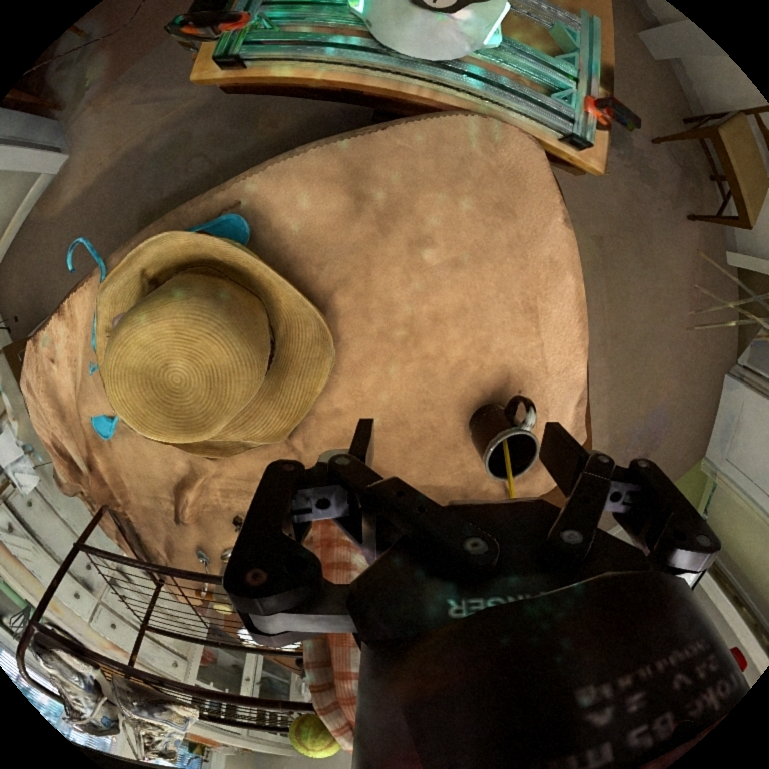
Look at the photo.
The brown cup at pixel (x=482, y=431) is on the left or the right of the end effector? right
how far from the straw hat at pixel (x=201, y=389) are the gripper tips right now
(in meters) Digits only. 0.239
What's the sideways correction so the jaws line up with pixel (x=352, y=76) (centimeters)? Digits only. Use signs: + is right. -8.8
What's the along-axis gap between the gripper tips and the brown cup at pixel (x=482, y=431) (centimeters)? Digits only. 21.2
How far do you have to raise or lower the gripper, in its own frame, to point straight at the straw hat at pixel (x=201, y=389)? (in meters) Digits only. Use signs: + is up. -0.016
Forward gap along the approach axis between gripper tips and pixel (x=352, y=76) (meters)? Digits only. 0.227
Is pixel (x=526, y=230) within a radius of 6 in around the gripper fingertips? No.
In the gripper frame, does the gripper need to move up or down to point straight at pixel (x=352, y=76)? up
